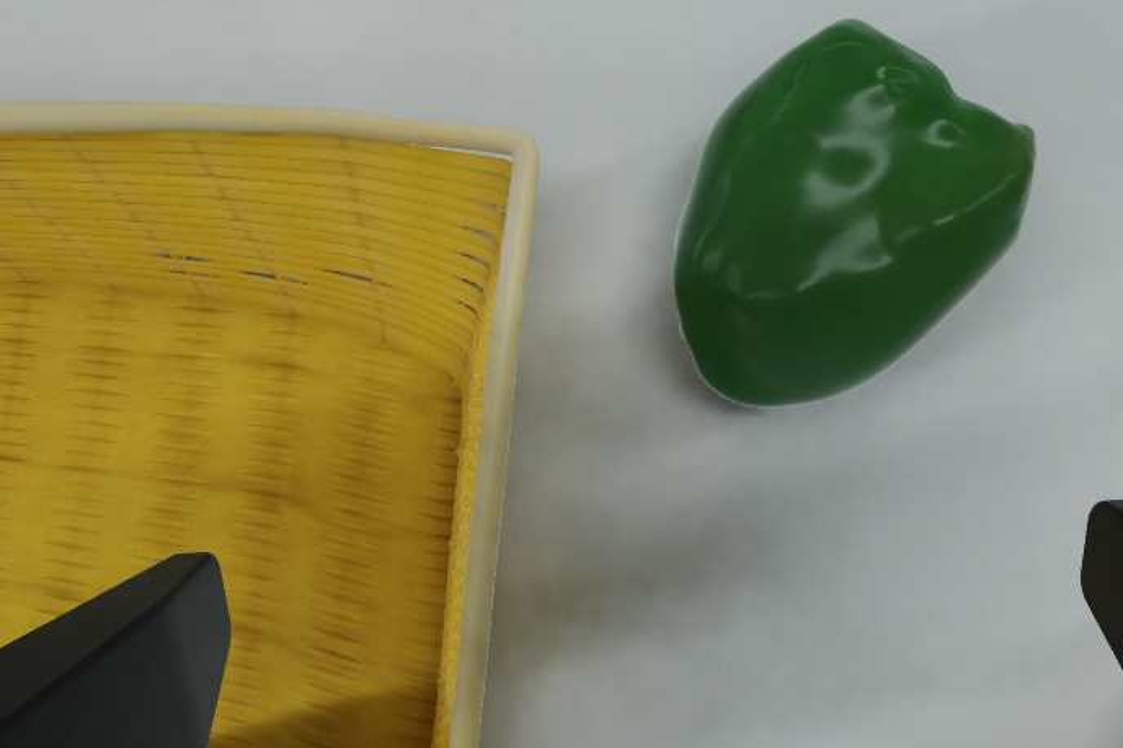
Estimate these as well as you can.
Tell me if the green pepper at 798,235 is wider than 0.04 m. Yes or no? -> yes
